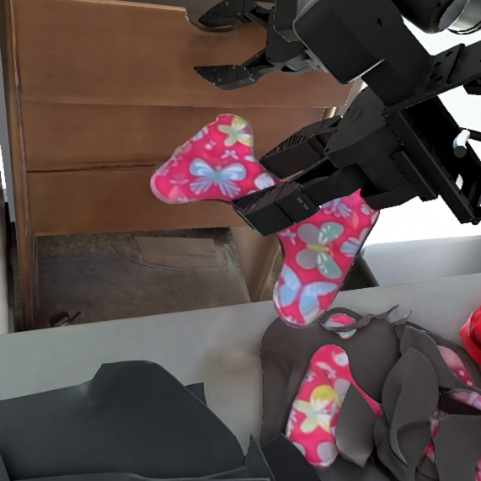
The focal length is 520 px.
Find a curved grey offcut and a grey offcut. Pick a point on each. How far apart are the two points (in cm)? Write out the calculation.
Curved grey offcut: pixel (463, 433), depth: about 50.4 cm
Grey offcut: pixel (418, 384), depth: about 53.5 cm
Gap across the image: about 5.1 cm
Depth gap = 53.5 - 50.4 = 3.1 cm
Distance = sqrt(gap across the image^2 + depth gap^2) = sqrt(5.1^2 + 3.1^2) = 6.0 cm
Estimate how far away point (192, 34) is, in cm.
77.1
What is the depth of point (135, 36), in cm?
75.1
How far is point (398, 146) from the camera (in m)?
0.317
